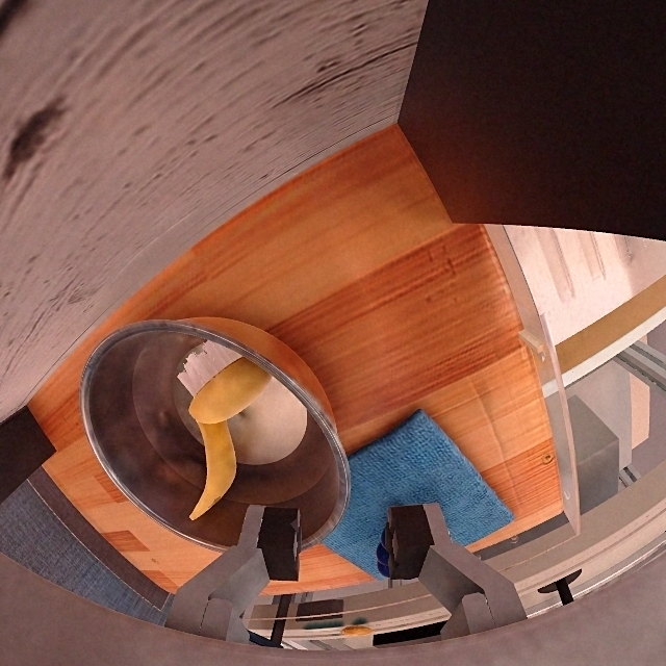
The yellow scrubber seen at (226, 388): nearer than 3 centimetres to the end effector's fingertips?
Nope

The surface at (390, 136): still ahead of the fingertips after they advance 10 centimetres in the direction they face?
Nope

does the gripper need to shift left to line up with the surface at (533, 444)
Nope

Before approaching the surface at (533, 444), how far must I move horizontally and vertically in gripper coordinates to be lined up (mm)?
Right by 102 millimetres, down by 19 millimetres

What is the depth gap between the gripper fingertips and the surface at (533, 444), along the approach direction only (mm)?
~51 millimetres

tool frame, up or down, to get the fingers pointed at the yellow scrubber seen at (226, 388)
Up

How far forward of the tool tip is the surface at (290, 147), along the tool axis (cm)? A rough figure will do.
~3 centimetres

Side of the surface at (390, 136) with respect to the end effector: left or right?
Right

